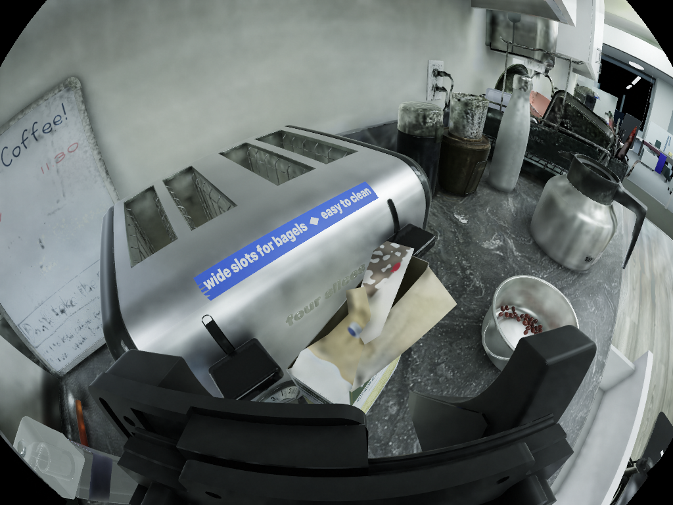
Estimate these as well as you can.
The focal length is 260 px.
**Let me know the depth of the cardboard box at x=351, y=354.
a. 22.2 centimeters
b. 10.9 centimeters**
b. 10.9 centimeters

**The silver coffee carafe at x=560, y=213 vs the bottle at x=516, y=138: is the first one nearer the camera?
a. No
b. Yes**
b. Yes

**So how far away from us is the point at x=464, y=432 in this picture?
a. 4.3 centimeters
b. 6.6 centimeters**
b. 6.6 centimeters

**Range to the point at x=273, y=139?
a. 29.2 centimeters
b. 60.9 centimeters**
a. 29.2 centimeters

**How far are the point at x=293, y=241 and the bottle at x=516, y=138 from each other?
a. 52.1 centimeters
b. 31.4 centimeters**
a. 52.1 centimeters

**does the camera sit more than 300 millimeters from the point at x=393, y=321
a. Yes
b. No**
b. No

